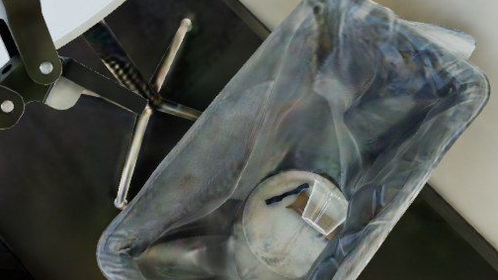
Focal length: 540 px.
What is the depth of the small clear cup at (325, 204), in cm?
104.0
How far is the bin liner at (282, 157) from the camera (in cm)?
68.4
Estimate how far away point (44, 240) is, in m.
1.500
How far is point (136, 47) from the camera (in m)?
1.648
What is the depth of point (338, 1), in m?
0.758
